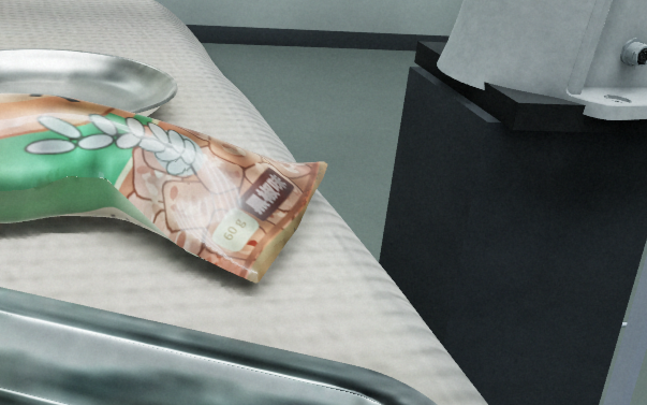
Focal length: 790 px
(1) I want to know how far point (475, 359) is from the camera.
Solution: Around 22.9 inches.
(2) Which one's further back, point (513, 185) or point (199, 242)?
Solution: Point (513, 185).
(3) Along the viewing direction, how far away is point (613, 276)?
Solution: Around 22.9 inches.
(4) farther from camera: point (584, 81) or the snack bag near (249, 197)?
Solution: Point (584, 81).
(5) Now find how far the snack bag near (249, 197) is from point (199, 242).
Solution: Around 1.1 inches.
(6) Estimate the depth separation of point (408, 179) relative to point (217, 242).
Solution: Around 14.1 inches.
